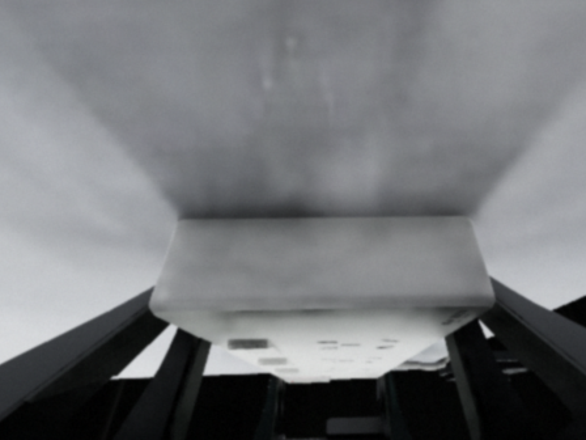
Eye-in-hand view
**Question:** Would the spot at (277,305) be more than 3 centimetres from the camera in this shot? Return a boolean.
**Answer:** True

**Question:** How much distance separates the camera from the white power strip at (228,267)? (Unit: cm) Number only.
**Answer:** 7.2

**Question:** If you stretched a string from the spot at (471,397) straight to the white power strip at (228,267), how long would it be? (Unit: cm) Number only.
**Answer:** 7.8

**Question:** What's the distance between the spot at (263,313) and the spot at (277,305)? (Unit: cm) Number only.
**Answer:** 0.5

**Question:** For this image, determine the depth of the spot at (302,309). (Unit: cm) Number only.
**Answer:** 6.5

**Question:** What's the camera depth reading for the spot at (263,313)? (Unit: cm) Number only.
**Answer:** 6.8

